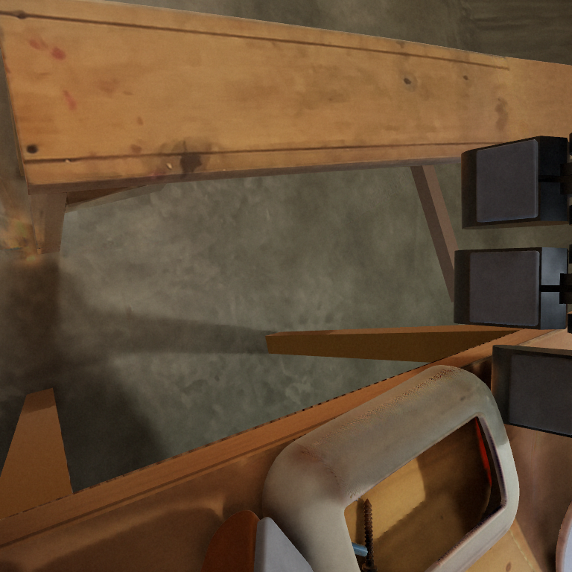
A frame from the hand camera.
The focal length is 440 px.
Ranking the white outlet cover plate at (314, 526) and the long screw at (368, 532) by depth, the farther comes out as the long screw.
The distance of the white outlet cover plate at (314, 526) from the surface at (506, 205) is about 4.8 inches.
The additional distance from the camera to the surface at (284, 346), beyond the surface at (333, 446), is 29.1 inches.
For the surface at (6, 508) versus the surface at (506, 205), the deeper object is the surface at (6, 508).
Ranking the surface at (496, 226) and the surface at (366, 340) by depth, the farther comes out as the surface at (366, 340).
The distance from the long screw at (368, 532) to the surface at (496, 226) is 4.7 inches.
